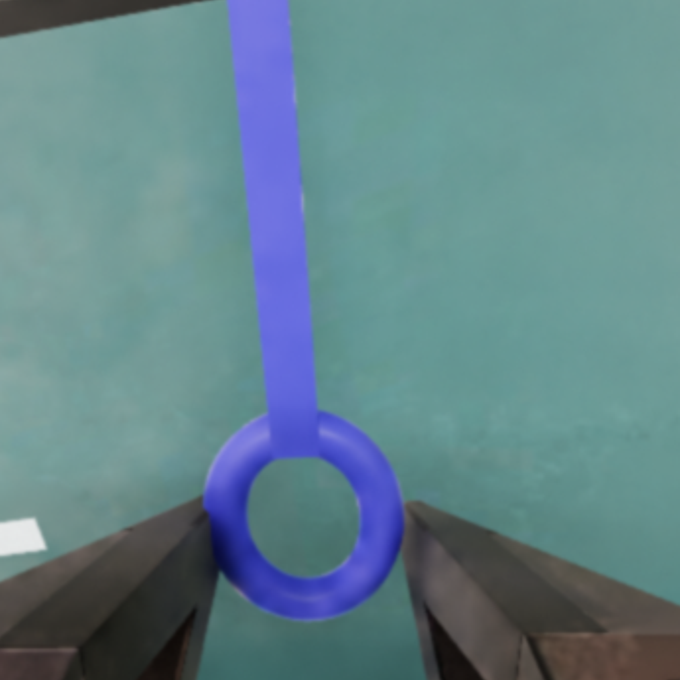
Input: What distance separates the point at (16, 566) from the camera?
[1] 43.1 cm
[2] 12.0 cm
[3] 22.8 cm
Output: [3] 22.8 cm
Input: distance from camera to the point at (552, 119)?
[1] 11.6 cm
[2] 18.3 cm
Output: [2] 18.3 cm
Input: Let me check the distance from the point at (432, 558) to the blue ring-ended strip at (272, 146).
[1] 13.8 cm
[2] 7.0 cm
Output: [2] 7.0 cm
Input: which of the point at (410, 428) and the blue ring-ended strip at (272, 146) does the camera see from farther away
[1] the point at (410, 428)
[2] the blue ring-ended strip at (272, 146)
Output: [1] the point at (410, 428)
